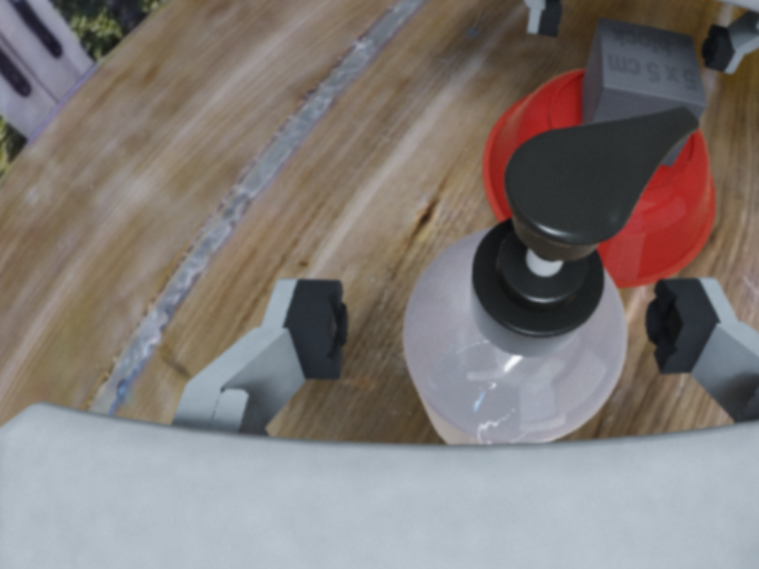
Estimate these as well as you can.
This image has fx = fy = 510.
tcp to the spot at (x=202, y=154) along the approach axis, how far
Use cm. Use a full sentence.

Along the gripper's pointing direction, the spot at (x=202, y=154) lies ahead of the fingertips by 22.4 centimeters.

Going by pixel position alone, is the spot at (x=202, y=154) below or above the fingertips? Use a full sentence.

The spot at (x=202, y=154) appears above the fingertips in the image.

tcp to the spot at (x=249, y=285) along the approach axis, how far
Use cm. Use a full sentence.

Along the gripper's pointing direction, the spot at (x=249, y=285) lies ahead of the fingertips by 13.0 centimeters.

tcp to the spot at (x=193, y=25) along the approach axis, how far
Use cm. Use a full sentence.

Along the gripper's pointing direction, the spot at (x=193, y=25) lies ahead of the fingertips by 36.7 centimeters.

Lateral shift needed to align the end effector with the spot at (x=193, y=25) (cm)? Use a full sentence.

The arm's lateral step to align the jaws with the spot at (x=193, y=25) is 25.6 centimeters left.

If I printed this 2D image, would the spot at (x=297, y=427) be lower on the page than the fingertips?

Yes.

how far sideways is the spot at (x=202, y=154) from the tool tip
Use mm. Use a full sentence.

In the left-right direction, the spot at (x=202, y=154) is displaced from the claw by 195 millimeters left.

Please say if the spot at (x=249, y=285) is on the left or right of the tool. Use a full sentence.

With the gripper as reference, the spot at (x=249, y=285) sits to the left.

